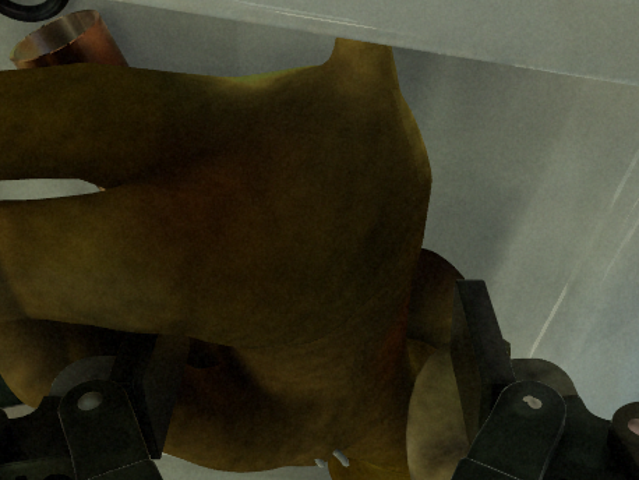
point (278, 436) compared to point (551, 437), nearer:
point (551, 437)
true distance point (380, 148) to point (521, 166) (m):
0.08
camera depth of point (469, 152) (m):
0.21
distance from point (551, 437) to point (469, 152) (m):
0.10
